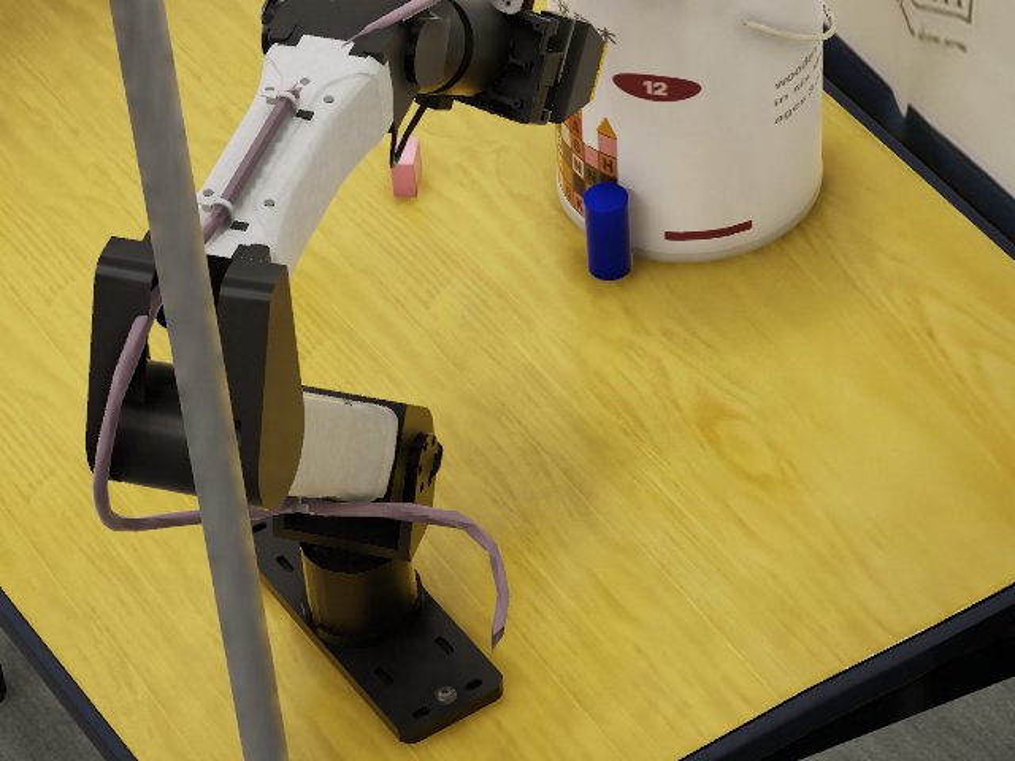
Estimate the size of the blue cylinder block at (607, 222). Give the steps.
Physical size ≈ 6.4 cm
Endpoints: (605, 182), (610, 280)
Size in pixels = sqrt((610 - 605)^2 + (280 - 182)^2) = 98 px
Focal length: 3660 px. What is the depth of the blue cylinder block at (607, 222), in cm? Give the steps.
Depth = focal length * physical size / size in pixels = 3660 * 6.4 / 98 = 239.0 cm
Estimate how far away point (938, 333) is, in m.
2.251
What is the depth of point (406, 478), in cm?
202.2
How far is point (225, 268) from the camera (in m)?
1.757
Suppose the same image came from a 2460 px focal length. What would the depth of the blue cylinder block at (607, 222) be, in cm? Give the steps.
Depth = focal length * physical size / size in pixels = 2460 * 6.4 / 98 = 160.7 cm
